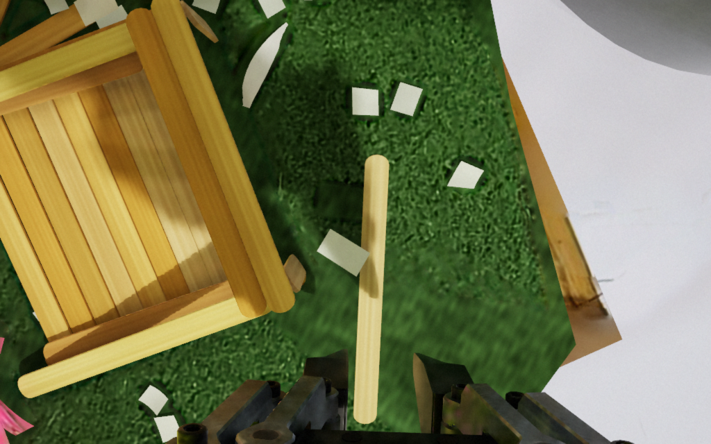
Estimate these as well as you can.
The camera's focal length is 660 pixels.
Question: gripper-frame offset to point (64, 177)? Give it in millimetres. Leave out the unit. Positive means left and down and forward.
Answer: [122, -63, 30]

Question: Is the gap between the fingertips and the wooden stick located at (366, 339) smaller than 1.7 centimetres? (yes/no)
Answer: no

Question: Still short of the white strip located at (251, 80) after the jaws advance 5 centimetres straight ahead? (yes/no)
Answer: no

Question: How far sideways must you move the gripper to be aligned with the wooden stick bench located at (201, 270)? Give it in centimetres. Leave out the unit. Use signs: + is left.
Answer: 7.0

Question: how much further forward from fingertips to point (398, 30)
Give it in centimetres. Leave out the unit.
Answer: 3.4

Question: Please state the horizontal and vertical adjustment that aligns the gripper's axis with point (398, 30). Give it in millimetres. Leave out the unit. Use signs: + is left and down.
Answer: [-8, -120]

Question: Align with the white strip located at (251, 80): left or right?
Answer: left

